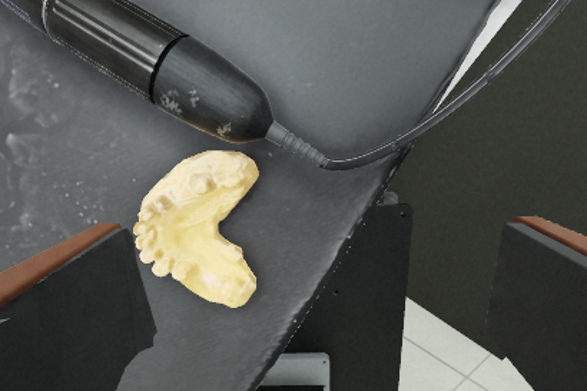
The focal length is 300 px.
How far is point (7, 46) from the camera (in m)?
0.126
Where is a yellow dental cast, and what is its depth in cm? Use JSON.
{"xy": [173, 204], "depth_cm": 12.8}
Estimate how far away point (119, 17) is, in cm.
10.0
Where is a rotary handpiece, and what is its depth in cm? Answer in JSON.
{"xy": [244, 118], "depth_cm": 10.7}
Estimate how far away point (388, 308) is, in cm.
58.8
